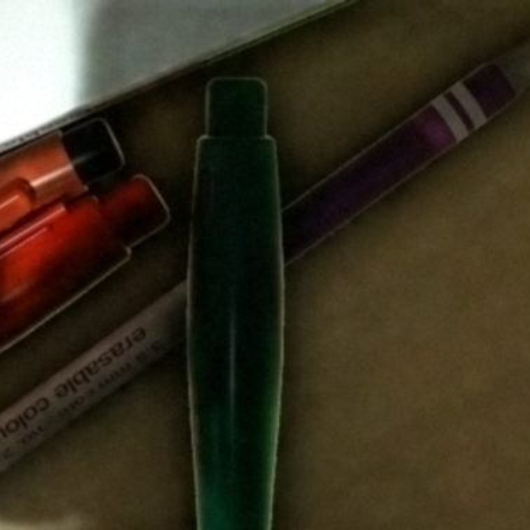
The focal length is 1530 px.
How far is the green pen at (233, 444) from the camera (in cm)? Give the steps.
Actual size ~ 1.2 cm
Edge pixels: (193, 444), (276, 444)
Size in the image = 276 - 193 = 83 px
Distance from the camera = focal length * actual size / size in the image = 1530 * 1.2 / 83 = 22.1 cm
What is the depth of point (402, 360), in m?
0.224
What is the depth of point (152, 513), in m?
0.227
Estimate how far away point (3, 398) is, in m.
0.224
